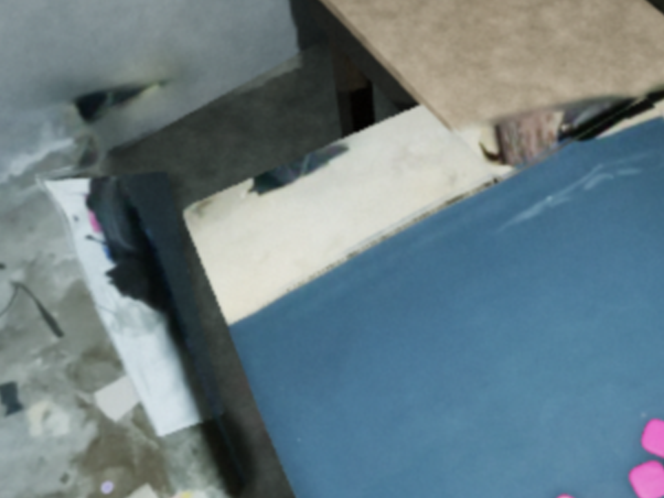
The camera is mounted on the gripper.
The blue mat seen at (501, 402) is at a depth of 77.3 cm.
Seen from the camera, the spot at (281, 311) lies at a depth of 87.5 cm.
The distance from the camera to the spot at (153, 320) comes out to 143.2 cm.
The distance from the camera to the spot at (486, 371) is 79.4 cm.
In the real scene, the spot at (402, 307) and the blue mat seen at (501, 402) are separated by 16.8 cm, point to point.
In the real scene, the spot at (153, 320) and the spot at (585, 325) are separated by 90.9 cm, point to point.
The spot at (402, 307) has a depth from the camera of 84.8 cm.
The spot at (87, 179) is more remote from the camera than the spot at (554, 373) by 77.7 cm.
